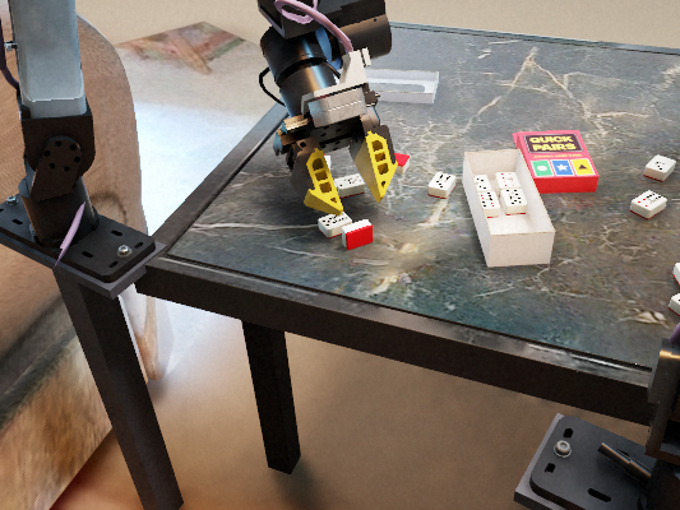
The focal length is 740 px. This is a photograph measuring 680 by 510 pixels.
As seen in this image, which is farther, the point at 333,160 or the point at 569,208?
the point at 333,160

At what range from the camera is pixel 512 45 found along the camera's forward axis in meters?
1.080

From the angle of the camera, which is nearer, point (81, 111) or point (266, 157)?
point (81, 111)

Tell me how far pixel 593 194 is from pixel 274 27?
37.2cm

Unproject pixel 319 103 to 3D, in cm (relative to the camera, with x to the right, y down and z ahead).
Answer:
(-1.8, -13.1, 64.1)

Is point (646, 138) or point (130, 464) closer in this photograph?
point (646, 138)

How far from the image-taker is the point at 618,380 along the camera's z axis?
0.594 metres

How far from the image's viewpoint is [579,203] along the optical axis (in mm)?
777

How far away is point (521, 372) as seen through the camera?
2.061 feet

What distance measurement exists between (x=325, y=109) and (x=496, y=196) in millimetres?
243

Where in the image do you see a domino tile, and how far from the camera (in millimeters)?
(362, 237), 732 millimeters

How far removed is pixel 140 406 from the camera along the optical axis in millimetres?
939

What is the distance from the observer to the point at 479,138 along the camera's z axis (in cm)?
88.6

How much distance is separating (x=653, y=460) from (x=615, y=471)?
0.029 m

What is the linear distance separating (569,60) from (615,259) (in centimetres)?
42.9

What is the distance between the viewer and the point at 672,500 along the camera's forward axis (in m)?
0.456

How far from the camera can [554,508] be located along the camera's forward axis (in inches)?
19.98

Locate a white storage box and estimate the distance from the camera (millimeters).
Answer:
(530, 247), 693 millimeters

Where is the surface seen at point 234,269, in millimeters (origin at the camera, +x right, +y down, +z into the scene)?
(-104, 14, 721)
